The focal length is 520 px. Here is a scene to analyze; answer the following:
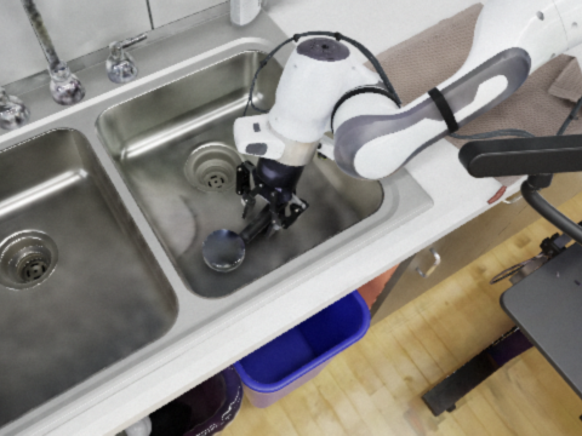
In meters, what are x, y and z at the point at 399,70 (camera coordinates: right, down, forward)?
(0.203, -0.277, 0.989)

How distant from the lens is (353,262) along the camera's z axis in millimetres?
791

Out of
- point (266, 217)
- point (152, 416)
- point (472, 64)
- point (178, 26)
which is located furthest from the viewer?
point (152, 416)

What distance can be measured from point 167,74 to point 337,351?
25.40 inches

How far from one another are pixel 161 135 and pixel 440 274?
87.0 centimetres

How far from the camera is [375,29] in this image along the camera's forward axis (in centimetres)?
104.2

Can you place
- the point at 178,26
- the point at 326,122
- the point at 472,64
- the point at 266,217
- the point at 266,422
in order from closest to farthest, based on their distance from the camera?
the point at 472,64 → the point at 326,122 → the point at 266,217 → the point at 178,26 → the point at 266,422

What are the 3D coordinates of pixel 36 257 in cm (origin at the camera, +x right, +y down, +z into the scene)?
(-47.1, 7.3, 94.1)

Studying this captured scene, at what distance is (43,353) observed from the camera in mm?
808

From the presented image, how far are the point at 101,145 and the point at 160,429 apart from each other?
2.134 feet

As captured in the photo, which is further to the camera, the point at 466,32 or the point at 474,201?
the point at 466,32

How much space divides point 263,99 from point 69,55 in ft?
1.25

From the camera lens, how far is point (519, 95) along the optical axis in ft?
3.20

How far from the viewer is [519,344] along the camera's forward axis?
1.38 metres

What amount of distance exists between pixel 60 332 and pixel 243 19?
656 millimetres

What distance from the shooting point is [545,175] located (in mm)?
559

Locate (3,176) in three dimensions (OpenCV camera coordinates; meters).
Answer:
(-0.500, -0.073, 0.878)

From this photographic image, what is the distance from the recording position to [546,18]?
0.63 m

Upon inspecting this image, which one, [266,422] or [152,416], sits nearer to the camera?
[152,416]

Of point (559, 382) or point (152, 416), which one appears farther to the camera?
point (559, 382)

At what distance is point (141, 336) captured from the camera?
83.2 centimetres

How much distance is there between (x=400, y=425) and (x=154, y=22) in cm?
123.1

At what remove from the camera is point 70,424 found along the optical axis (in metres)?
0.65
